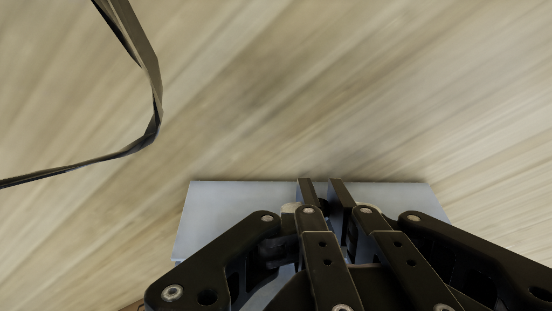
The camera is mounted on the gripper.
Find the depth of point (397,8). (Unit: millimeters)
about 123 mm
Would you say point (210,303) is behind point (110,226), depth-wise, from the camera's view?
no
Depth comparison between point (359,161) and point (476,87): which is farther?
point (359,161)
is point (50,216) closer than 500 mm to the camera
yes
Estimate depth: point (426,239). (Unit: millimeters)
about 124 mm
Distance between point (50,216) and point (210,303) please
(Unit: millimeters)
about 197 mm
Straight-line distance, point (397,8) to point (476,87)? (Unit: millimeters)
about 66 mm
